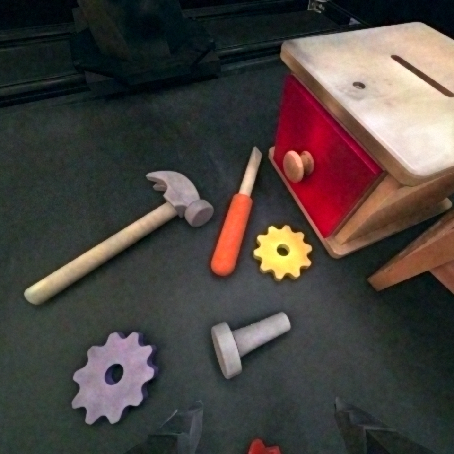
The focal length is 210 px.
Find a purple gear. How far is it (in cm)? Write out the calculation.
Location: (92, 378)
Opposite edges: (89, 349), (139, 404)
Size in pixels = sqrt((139 - 89)**2 + (404 - 349)**2) = 74 px
Actual size ~ 5.2 cm
Distance = focal length * actual size / size in pixels = 210 * 5.2 / 74 = 14.8 cm
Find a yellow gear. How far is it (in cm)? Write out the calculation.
Location: (277, 267)
Opposite edges: (262, 272), (302, 232)
Size in pixels = sqrt((302 - 262)**2 + (272 - 232)**2) = 57 px
Actual size ~ 5.5 cm
Distance = focal length * actual size / size in pixels = 210 * 5.5 / 57 = 20.3 cm
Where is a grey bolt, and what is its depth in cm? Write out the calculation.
Location: (239, 344)
Opposite edges: (216, 354), (290, 324)
Size in pixels = sqrt((290 - 216)**2 + (354 - 324)**2) = 80 px
Actual size ~ 5.7 cm
Distance = focal length * actual size / size in pixels = 210 * 5.7 / 80 = 15.0 cm
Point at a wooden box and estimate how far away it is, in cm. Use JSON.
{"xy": [396, 118], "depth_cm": 12.3}
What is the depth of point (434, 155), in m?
0.109
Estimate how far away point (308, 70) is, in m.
0.147
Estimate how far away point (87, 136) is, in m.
0.265
